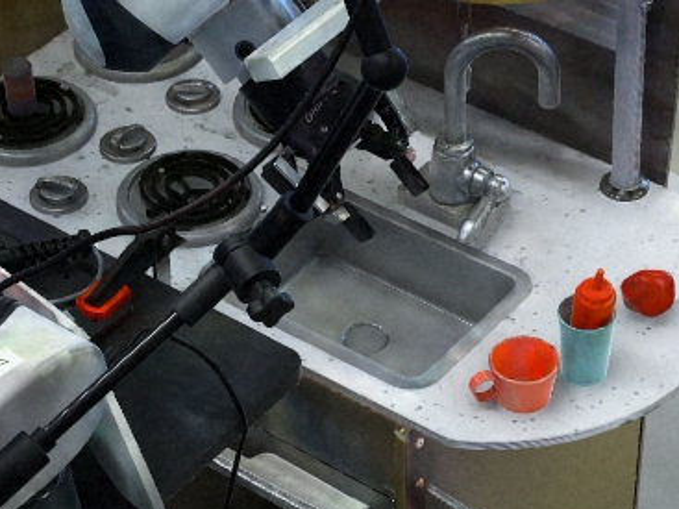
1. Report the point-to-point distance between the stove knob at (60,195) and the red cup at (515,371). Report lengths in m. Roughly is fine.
0.5 meters
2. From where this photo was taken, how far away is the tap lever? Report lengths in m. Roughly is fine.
2.1 meters
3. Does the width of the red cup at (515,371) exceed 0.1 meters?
Nope
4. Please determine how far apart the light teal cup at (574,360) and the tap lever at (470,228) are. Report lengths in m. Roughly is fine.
0.2 meters
